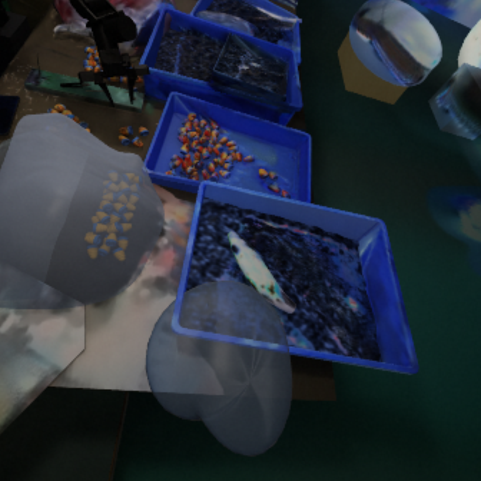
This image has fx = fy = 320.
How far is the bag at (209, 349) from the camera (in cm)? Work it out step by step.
True span ≈ 30.2 cm
Edges: (159, 318), (291, 400)
Apparent span = √((291 − 159)² + (400 − 318)²) = 155 px
Distance = focal length × true span ÷ apparent span = 320 × 30.2 ÷ 155 = 62.3 cm
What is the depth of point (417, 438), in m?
1.473
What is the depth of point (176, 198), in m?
0.915
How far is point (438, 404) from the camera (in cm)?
158.9
